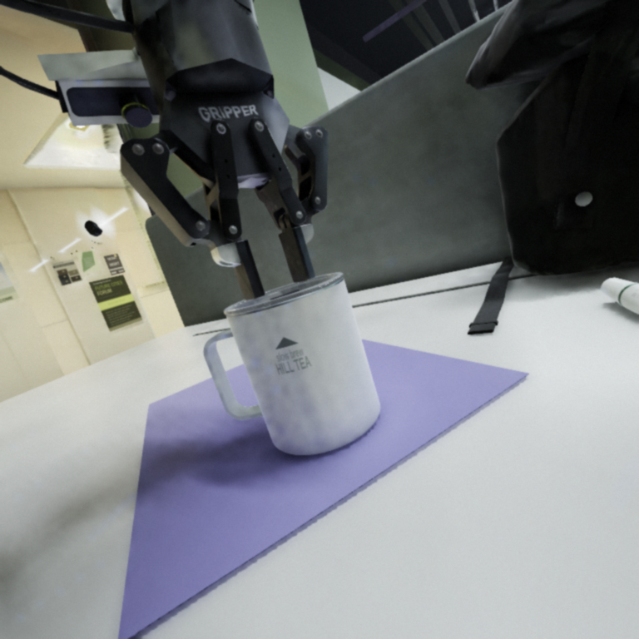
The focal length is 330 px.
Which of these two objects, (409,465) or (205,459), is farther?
(205,459)

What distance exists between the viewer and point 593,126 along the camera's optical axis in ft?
1.161

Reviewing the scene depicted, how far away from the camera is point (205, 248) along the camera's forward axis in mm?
1064

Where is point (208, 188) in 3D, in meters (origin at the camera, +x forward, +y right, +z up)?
(0.218, -0.073, 0.086)

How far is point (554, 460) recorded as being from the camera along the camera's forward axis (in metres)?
0.156

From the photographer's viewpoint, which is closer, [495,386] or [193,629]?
[193,629]

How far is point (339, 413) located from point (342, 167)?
67.9cm

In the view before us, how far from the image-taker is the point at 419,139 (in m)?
0.653

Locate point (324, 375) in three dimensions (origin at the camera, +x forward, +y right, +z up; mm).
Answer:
(200, 3, -34)

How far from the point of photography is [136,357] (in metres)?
0.868

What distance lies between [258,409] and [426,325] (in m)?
0.241

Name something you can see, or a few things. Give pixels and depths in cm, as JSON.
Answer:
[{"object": "white mug", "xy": [334, 393], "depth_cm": 20.3}, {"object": "purple sheet", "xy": [180, 517], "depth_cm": 19.2}]

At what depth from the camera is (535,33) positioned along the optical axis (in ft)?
1.136

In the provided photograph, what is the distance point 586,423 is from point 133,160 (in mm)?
273

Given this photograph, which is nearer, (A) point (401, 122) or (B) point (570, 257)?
(B) point (570, 257)

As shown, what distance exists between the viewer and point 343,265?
0.831 m

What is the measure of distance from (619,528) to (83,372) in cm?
107.2

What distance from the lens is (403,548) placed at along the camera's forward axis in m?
0.136
